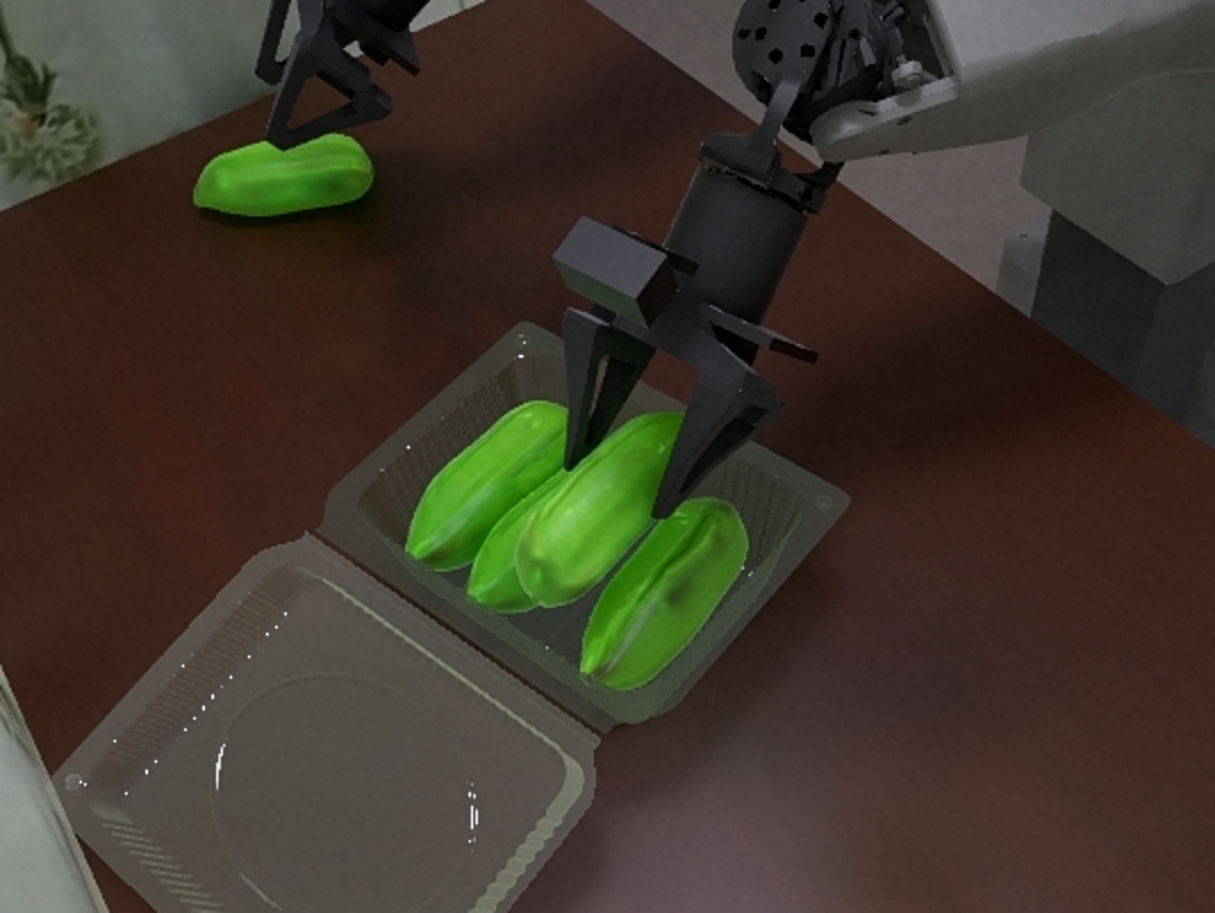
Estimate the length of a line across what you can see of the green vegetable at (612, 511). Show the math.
Actual size: about 4.5 cm
Edge pixels: (571, 472), (639, 537)
Size in pixels = sqrt((639 - 571)^2 + (537 - 472)^2) = 94 px
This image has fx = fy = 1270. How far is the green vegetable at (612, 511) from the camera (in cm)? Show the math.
Distance = focal length * actual size / size in pixels = 1270 * 4.5 / 94 = 60.8 cm
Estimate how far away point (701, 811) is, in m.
0.591
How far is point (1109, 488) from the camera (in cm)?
68.8
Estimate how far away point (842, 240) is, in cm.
83.1
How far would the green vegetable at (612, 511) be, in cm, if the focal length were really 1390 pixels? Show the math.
Distance = focal length * actual size / size in pixels = 1390 * 4.5 / 94 = 66.5 cm
